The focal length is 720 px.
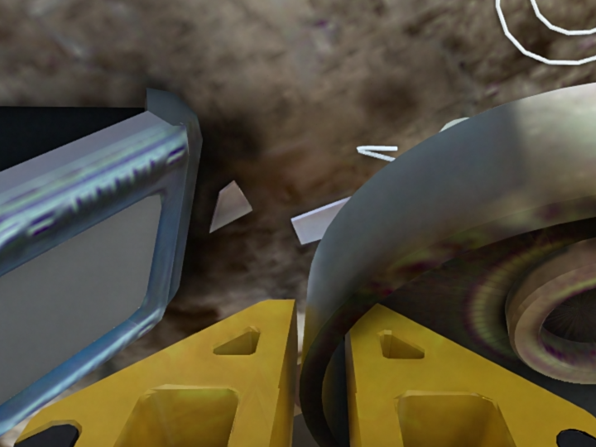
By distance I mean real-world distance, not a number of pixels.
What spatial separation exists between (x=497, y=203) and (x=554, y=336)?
1.86 inches

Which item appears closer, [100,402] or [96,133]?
[100,402]

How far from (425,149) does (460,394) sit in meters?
0.03

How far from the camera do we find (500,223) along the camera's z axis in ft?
0.23

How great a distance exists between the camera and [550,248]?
95mm

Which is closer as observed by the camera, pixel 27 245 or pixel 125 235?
pixel 27 245

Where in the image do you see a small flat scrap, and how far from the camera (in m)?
(224, 208), 0.264 m

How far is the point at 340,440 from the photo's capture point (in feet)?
0.34

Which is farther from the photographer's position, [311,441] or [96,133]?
[311,441]

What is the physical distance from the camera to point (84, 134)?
0.22m

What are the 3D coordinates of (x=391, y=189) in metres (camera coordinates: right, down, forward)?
(0.011, -0.004, 0.083)

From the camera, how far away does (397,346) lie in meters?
0.09

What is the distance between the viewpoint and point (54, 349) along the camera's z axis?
0.22 meters

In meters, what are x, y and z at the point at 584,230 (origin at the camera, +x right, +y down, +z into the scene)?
(0.037, 0.001, 0.092)

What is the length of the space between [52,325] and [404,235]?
6.53 inches

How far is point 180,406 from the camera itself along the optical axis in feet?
0.28

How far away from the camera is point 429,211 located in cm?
7.5
